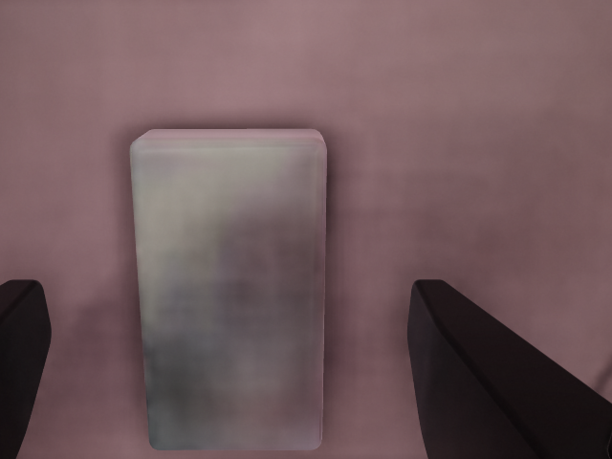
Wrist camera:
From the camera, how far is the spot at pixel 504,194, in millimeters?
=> Roughly 116 millimeters from the viewpoint.
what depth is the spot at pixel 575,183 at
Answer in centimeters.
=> About 11.6 centimeters.
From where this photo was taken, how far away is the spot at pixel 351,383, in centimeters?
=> 12.6 centimeters.
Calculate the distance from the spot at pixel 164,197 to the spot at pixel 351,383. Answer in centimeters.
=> 5.2 centimeters
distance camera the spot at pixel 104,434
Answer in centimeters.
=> Roughly 12.7 centimeters.
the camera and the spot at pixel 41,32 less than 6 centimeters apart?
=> no
